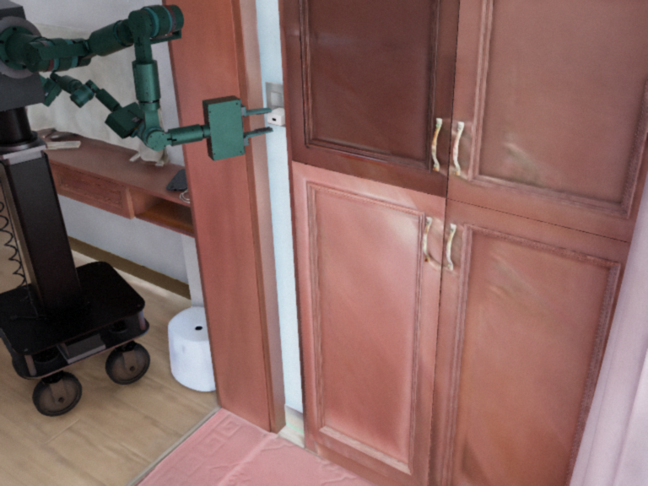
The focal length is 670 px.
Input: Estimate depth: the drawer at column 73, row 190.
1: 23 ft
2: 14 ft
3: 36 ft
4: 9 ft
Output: 4: 9 ft
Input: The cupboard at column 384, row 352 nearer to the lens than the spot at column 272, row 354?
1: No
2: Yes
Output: 2: Yes
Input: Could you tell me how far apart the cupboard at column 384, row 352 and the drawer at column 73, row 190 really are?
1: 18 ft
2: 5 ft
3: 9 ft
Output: 2: 5 ft
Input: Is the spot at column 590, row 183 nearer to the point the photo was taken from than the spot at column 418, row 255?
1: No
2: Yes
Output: 2: Yes
